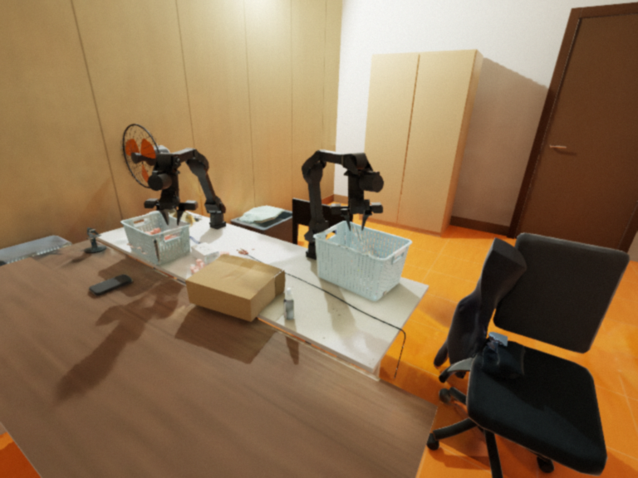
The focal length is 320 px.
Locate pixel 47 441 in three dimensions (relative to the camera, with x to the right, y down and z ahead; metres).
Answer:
(-0.554, 0.415, 0.650)

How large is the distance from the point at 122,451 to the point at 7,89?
183.4cm

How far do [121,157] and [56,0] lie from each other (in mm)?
813

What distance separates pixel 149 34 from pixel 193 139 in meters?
0.69

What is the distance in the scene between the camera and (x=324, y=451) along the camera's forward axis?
0.65m

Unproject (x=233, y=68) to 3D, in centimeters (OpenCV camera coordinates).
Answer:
(-70.5, -141.4, 263.3)

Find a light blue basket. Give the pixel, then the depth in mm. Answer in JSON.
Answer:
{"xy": [327, 251], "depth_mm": 1168}

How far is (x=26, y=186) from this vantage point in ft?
5.50

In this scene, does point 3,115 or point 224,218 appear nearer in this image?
point 3,115

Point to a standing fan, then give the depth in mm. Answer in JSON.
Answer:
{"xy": [144, 154], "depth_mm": 1851}

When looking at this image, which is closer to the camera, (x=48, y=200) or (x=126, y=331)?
(x=126, y=331)

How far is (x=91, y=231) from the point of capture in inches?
55.53

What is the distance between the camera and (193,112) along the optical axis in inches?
95.03

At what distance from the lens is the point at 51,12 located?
1606mm

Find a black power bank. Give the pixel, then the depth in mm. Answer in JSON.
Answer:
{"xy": [126, 280], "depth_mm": 1202}

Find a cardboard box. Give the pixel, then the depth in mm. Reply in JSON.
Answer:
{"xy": [243, 296], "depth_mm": 959}

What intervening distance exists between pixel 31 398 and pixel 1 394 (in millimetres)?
80

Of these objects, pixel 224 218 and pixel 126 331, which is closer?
pixel 126 331

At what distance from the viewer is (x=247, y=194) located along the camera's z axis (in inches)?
122.84

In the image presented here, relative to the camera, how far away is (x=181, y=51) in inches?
87.53

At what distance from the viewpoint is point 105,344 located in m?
0.91

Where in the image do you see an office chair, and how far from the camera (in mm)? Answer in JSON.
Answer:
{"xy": [532, 392], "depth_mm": 1153}
